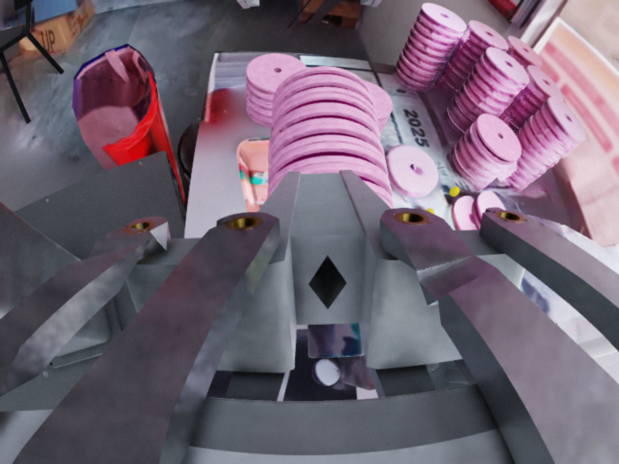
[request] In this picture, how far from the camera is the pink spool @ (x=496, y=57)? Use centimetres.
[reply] 37.7 centimetres
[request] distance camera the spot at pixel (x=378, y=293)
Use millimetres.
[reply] 48 millimetres
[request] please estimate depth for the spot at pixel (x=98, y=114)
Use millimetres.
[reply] 594 millimetres
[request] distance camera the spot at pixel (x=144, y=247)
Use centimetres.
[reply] 4.3 centimetres
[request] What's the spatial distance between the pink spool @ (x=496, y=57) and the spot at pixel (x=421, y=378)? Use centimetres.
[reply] 52.7 centimetres
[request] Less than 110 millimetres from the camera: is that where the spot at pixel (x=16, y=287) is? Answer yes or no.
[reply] no
